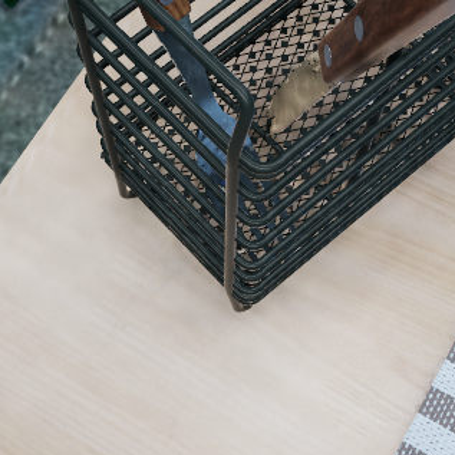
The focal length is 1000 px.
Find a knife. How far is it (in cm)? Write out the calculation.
Position in the image: (355, 48)
Endpoints: (338, 21), (370, 68)
Apparent span = sqrt((370 - 338)^2 + (68 - 21)^2) = 57 px
True span: about 1.4 cm
Depth = focal length * true span / apparent span = 1000 * 1.4 / 57 = 24.6 cm
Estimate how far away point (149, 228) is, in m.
0.377
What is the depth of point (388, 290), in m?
0.362
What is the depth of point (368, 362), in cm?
35.2
